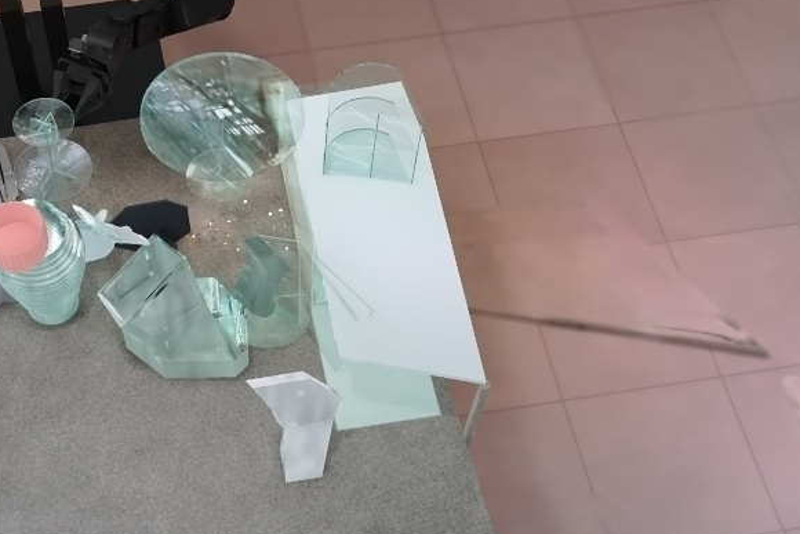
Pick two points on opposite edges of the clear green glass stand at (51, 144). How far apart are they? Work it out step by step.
Physical size ≈ 19.8 cm
Opposite edges: (51, 97), (53, 201)
Size in the image = √((53 - 51)² + (201 - 97)²) = 104 px
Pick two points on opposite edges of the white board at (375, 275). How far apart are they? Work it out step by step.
Physical size ≈ 22.5 cm
Opposite edges: (324, 289), (453, 256)
Size in the image = √((453 - 324)² + (289 - 256)²) = 133 px
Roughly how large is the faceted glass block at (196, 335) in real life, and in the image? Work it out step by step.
Physical size ≈ 27.3 cm
Opposite edges: (121, 267), (237, 373)
Size in the image = √((237 - 121)² + (373 - 267)²) = 157 px
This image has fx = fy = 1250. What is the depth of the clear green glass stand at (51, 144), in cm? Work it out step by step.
Distance = focal length · physical size / size in the image = 1250 · 19.8 / 104 = 238.0 cm
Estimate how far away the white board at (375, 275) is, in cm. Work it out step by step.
Distance = focal length · physical size / size in the image = 1250 · 22.5 / 133 = 211.5 cm
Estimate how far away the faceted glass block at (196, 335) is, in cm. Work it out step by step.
Distance = focal length · physical size / size in the image = 1250 · 27.3 / 157 = 217.4 cm
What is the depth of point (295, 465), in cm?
205.0
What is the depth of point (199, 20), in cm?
253.8
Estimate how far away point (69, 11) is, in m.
3.336
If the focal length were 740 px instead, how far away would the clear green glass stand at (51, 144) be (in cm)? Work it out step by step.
Distance = focal length · physical size / size in the image = 740 · 19.8 / 104 = 140.9 cm
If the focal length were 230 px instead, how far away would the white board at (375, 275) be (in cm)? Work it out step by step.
Distance = focal length · physical size / size in the image = 230 · 22.5 / 133 = 38.9 cm
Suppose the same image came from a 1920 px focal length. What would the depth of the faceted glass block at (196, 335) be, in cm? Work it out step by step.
Distance = focal length · physical size / size in the image = 1920 · 27.3 / 157 = 333.9 cm
